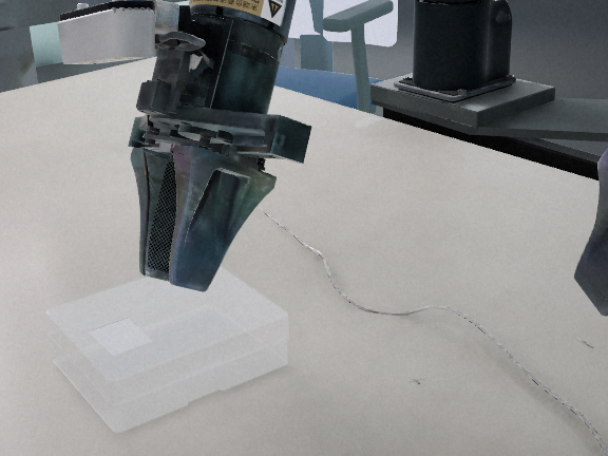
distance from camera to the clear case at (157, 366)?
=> Relative to the camera, the clear case at (157, 366) sits at a depth of 0.465 m.
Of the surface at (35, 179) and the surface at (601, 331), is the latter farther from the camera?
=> nope
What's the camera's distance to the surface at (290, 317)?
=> The estimated depth of the surface at (290, 317) from the camera is 0.573 m.
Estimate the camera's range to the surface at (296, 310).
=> The distance from the camera to the surface at (296, 310) is 0.580 m.
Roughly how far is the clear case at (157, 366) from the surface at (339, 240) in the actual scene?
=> From the clear case at (157, 366) to the surface at (339, 240) it is 0.237 m.
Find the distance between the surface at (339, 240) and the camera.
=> The surface at (339, 240) sits 0.671 m from the camera.
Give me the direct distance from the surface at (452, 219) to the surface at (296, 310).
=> A string stretched from the surface at (452, 219) to the surface at (296, 310) would measure 0.176 m.
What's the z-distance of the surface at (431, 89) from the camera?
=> Along the camera's viewing axis, the surface at (431, 89) is 0.889 m out.
